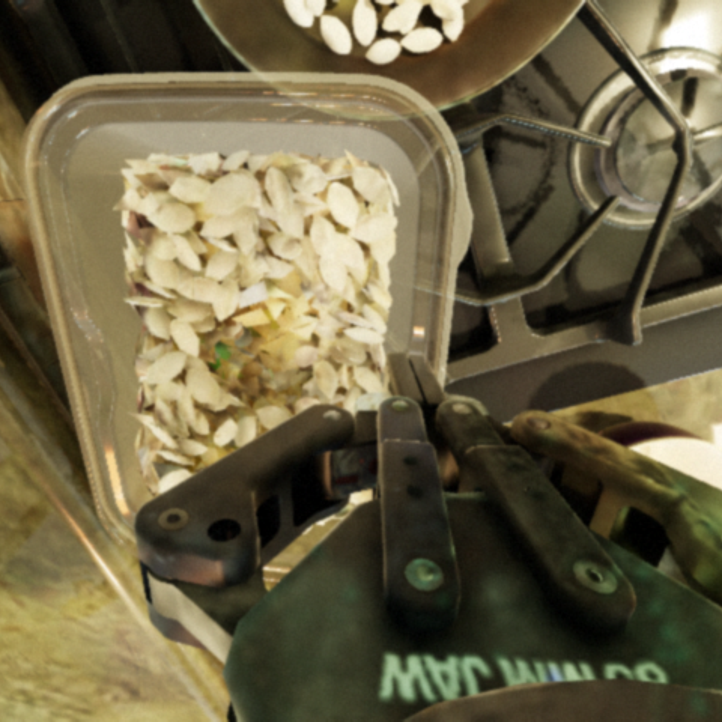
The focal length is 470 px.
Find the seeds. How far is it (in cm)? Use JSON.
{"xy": [273, 268], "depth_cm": 18.8}
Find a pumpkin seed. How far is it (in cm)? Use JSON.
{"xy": [339, 39], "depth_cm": 24.0}
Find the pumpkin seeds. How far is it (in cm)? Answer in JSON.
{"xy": [405, 12], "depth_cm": 22.9}
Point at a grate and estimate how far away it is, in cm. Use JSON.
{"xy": [485, 232], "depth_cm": 30.7}
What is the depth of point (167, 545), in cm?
8.0
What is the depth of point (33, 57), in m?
0.318
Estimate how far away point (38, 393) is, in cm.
24.9
